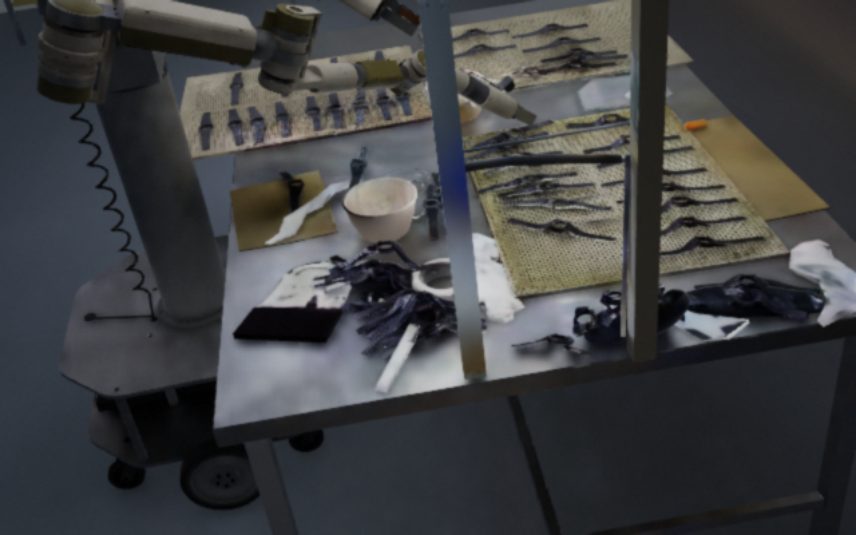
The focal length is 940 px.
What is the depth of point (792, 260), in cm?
160.2
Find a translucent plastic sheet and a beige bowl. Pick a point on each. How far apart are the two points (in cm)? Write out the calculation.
Translucent plastic sheet: pixel (606, 94), depth ≈ 223.5 cm
Beige bowl: pixel (363, 205), depth ≈ 186.6 cm
Offset across the image ≈ 62.7 cm
Depth offset = 223.5 - 186.6 = 36.9 cm
Total distance = √(offset across the image² + depth offset²) = √(62.7² + 36.9²) = 72.8 cm
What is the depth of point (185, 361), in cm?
204.8
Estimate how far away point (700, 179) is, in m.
1.853
